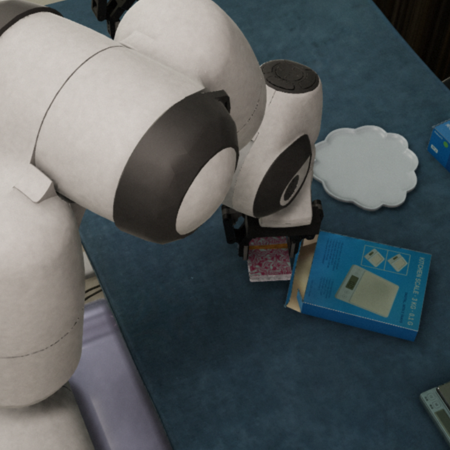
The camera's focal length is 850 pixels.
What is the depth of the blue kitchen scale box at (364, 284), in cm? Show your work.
Actual span ≈ 19.7 cm
Opposite edges: (292, 267), (423, 298)
Span in the image = √((423 - 292)² + (298 - 267)²) = 135 px
Depth = focal length × actual span / span in the image = 850 × 19.7 / 135 = 124.0 cm
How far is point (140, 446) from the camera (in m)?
1.48
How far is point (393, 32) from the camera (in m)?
1.65
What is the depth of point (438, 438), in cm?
112.8
